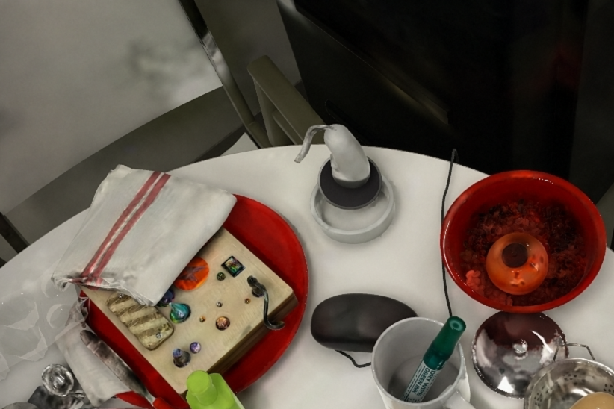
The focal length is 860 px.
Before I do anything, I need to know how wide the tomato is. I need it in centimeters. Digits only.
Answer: 6.0
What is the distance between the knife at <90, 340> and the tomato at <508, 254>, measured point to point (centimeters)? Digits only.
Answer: 43.5
